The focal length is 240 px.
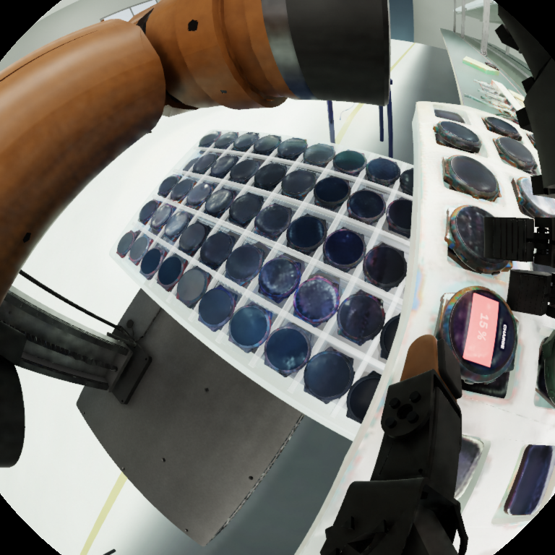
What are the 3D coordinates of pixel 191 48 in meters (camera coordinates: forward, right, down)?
(0.070, -0.039, -0.104)

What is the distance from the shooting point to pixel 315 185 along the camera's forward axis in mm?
333

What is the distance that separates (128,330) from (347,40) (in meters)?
0.781

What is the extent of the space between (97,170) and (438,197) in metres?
0.219

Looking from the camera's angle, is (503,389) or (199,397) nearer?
(503,389)

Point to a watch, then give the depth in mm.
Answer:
(481, 331), 93 mm

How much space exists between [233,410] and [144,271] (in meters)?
0.340

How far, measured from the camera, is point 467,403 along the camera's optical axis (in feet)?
0.277

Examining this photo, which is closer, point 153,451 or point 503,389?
point 503,389

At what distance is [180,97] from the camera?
0.111 meters

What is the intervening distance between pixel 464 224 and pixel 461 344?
0.269ft

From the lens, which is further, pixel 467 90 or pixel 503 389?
pixel 467 90

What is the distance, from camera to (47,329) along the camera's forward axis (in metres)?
0.336

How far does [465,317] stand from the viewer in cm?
9.9

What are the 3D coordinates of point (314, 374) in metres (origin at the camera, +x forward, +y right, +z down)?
(0.240, 0.039, 0.103)

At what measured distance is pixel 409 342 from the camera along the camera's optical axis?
110 millimetres

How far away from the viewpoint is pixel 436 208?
0.472 ft

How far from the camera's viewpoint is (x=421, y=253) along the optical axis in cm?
13.2
